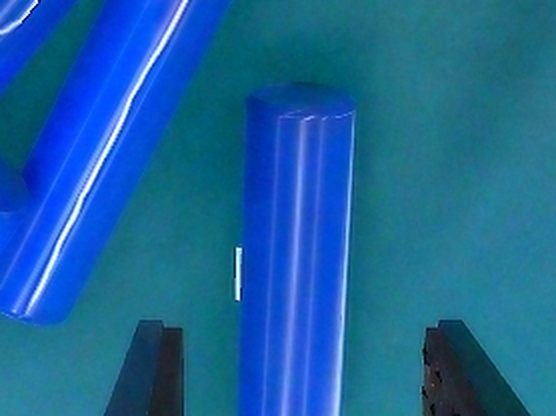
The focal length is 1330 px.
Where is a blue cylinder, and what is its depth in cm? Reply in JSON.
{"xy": [275, 389], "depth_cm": 22.2}
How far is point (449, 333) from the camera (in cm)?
18.7
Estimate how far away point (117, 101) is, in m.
0.21
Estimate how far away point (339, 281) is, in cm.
22.0
